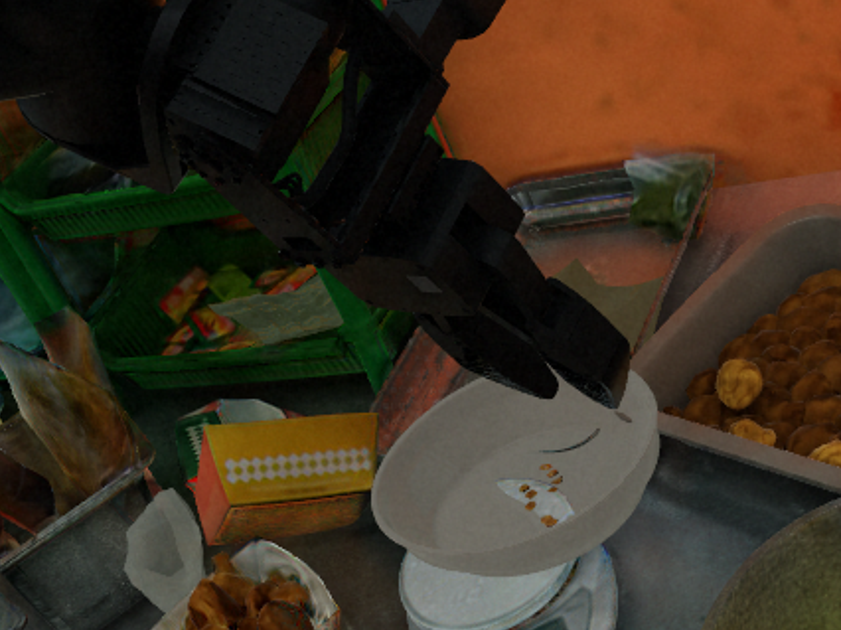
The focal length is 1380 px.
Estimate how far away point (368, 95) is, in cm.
62.9
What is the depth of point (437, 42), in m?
0.606
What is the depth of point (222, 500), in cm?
81.7
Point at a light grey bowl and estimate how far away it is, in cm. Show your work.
Position in the image: (427, 480)
Endpoints: (371, 503), (659, 444)
Size in pixels = sqrt((659 - 371)**2 + (503 - 444)**2) = 294 px
Actual size ~ 16.5 cm
Distance from the camera = focal length * actual size / size in pixels = 1380 * 16.5 / 294 = 77.4 cm
